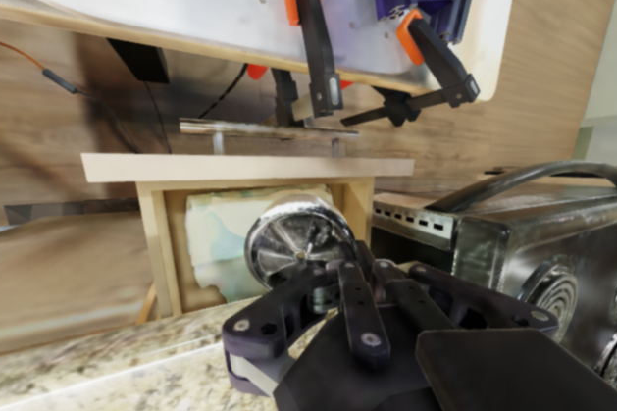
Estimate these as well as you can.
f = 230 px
The Euclidean distance from the gripper fingertips to the drawer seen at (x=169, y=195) is 0.208 metres.
